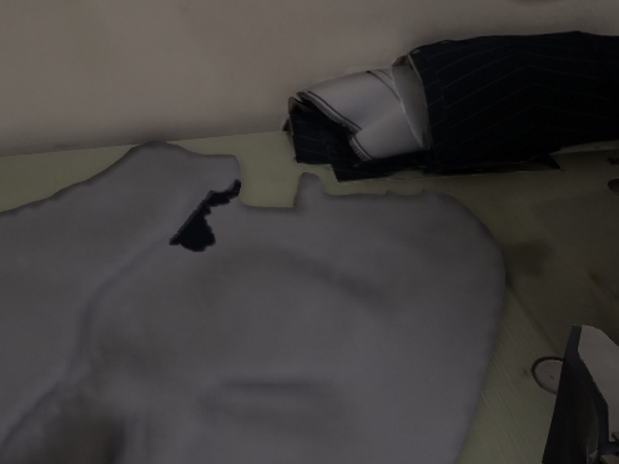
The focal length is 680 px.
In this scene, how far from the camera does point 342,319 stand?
1.286ft

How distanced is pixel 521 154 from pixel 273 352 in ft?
0.880

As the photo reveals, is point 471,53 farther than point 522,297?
Yes

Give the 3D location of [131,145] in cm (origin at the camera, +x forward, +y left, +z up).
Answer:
(55.3, 14.7, 7.2)

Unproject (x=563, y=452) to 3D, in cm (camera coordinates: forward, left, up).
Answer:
(10.8, -3.9, -3.4)

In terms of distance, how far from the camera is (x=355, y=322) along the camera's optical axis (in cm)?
39.0

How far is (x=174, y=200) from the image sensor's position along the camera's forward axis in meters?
0.481

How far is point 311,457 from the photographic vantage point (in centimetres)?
32.5

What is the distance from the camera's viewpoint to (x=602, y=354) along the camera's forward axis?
107 mm

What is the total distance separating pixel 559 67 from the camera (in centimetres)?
53.1

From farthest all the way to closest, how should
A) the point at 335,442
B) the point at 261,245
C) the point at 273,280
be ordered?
the point at 261,245, the point at 273,280, the point at 335,442

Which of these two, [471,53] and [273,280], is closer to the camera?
[273,280]

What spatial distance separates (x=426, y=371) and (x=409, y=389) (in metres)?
0.017

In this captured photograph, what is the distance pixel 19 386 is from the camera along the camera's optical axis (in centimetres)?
34.6

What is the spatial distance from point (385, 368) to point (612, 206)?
23.9cm

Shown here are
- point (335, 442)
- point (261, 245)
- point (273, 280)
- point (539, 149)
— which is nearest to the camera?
point (335, 442)

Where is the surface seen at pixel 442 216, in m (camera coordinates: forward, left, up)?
(0.479, -0.091, 0.011)

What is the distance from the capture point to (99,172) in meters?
0.515

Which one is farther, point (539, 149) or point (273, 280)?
point (539, 149)

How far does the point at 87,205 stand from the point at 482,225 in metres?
0.277

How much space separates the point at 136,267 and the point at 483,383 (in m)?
0.219

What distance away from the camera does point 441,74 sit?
0.523 m

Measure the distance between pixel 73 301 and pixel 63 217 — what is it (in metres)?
0.092
